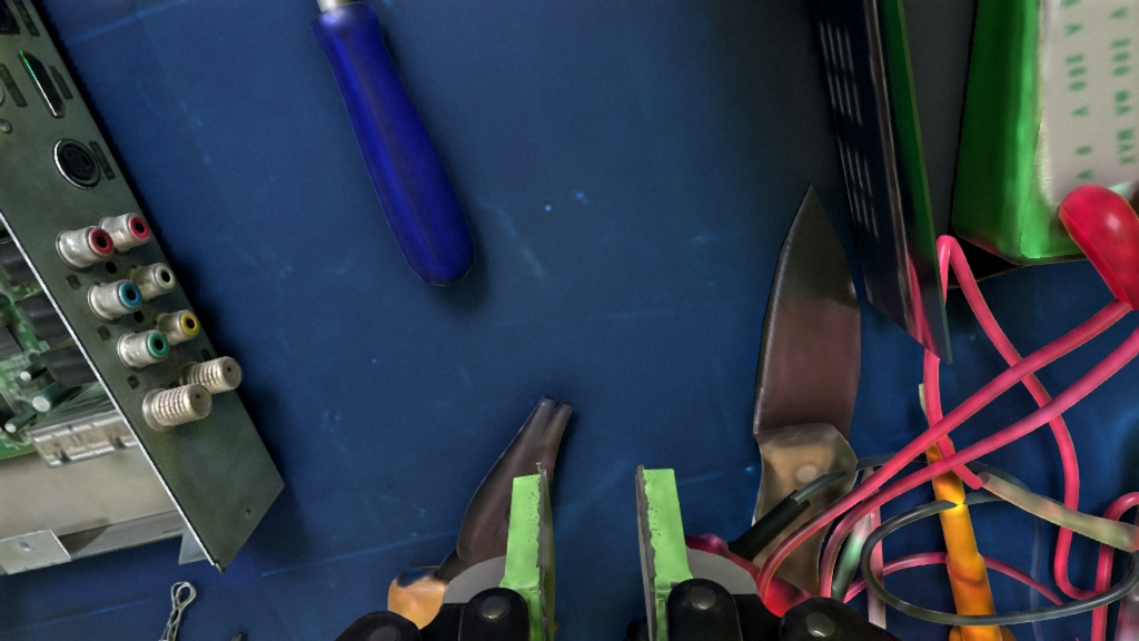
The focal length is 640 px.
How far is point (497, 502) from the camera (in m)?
0.200
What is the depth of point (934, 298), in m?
0.139
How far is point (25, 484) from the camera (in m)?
0.211
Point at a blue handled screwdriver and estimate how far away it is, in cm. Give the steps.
Location: (348, 36)
Opposite edges: (360, 153), (424, 124)
Size in the image = sqrt((424 - 360)^2 + (153 - 124)^2) = 70 px
Physical size: about 1.7 cm
Distance from the camera = focal length * physical size / size in the image = 640 * 1.7 / 70 = 15.5 cm
